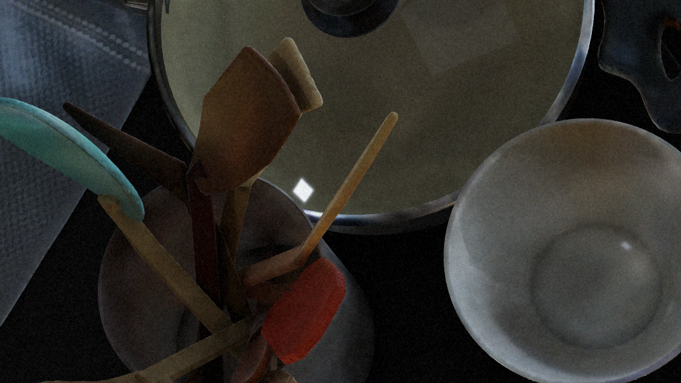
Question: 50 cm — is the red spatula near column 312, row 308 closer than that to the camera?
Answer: no

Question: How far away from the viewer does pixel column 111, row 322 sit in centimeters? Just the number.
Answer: 120

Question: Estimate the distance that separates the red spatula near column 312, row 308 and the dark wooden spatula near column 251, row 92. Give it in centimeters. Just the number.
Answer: 12

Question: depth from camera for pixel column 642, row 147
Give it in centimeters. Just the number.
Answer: 123

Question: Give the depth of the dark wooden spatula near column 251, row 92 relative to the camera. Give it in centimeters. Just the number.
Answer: 111

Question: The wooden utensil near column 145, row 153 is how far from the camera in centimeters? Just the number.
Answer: 118

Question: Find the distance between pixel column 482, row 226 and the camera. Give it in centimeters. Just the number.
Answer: 125

